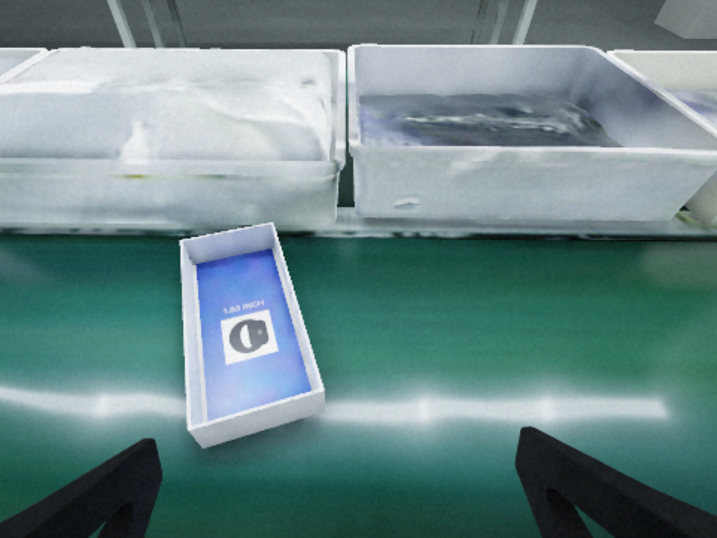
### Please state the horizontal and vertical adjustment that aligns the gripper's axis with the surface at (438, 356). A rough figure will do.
To line the gripper up with the surface at (438, 356) in its own frame, it should move 7 centimetres to the right and 5 centimetres down.

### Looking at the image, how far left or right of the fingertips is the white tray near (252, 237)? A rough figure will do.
It comes to 6 centimetres to the left.

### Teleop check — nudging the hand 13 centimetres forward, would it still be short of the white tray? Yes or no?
yes

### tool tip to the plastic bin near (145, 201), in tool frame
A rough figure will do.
15 centimetres to the left, 4 centimetres up and 23 centimetres forward, gripper frame.

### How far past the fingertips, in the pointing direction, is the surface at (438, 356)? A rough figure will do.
Something like 13 centimetres.

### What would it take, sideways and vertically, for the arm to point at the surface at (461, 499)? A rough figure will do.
6 centimetres to the right and 9 centimetres down, roughly.

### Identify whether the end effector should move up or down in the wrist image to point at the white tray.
Move the hand up.

